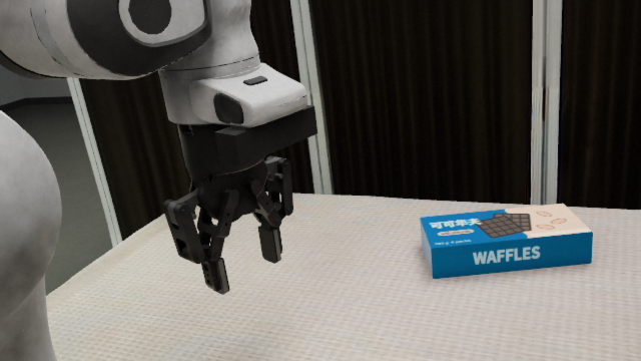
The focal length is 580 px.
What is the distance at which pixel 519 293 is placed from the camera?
72.3 centimetres

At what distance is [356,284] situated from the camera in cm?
79.1

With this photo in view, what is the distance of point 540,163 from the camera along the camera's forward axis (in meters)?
1.339

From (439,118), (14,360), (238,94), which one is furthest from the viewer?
(439,118)

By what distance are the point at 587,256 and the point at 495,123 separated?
637 millimetres

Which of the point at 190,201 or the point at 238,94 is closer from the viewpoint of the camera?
the point at 238,94

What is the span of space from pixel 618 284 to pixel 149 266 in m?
0.669

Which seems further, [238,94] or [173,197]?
[173,197]

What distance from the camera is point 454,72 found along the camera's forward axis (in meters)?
1.346

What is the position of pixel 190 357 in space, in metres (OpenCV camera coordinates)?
(-0.153, 0.209, 0.685)

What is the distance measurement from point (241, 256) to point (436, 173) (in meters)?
0.703

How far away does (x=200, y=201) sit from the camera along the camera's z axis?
20.25 inches

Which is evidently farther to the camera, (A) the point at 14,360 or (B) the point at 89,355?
(B) the point at 89,355

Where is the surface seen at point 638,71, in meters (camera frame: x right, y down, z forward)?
(0.689, -0.235, 1.255)

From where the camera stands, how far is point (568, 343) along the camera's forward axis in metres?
0.626

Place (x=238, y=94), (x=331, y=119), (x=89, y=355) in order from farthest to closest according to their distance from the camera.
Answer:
1. (x=331, y=119)
2. (x=89, y=355)
3. (x=238, y=94)

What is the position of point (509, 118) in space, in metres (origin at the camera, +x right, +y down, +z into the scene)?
(0.435, -0.142, 1.336)

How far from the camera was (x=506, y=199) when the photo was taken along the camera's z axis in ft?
4.628

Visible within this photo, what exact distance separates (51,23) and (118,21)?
0.156 ft

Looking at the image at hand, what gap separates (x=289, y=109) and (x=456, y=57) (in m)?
0.956

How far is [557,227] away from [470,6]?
0.675 meters

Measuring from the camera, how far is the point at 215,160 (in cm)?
49.9

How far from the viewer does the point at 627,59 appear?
1248mm
